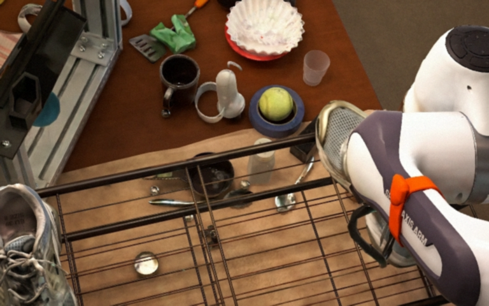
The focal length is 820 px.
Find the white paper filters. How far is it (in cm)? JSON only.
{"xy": [255, 25], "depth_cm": 171.2}
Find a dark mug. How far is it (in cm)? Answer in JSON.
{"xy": [177, 88], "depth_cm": 154.5}
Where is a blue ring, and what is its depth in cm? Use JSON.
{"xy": [293, 126], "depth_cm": 159.4}
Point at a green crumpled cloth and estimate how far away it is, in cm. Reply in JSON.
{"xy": [176, 46], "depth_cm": 166.7}
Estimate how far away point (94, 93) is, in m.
1.577
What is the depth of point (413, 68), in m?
2.680
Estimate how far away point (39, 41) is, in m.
1.339
